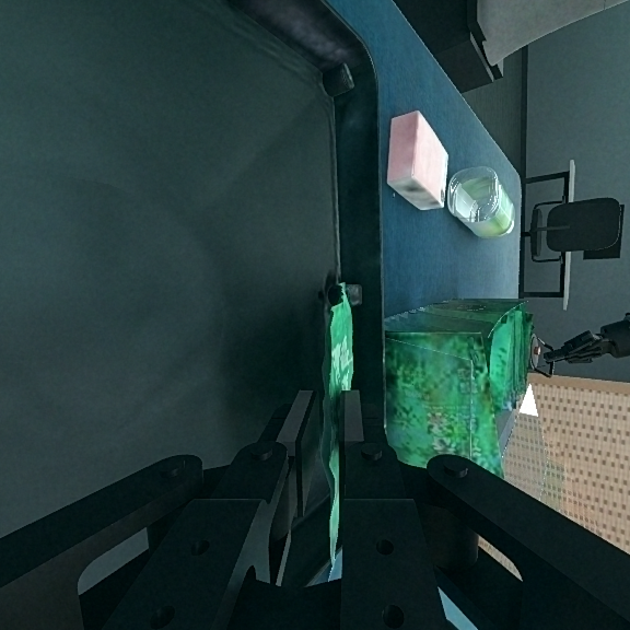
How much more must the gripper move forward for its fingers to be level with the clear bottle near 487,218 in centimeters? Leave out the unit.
29.2
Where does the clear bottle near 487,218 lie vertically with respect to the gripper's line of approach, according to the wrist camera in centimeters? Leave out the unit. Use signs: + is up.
10.8
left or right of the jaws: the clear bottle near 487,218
right
